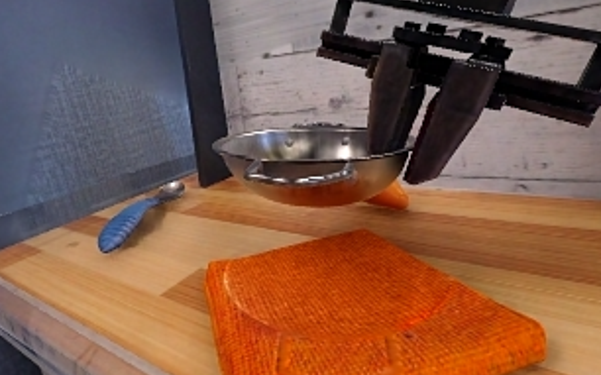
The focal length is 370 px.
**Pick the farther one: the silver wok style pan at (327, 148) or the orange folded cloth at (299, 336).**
the silver wok style pan

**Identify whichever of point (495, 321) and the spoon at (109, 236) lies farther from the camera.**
the spoon at (109, 236)

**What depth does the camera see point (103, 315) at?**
approx. 17.5 cm

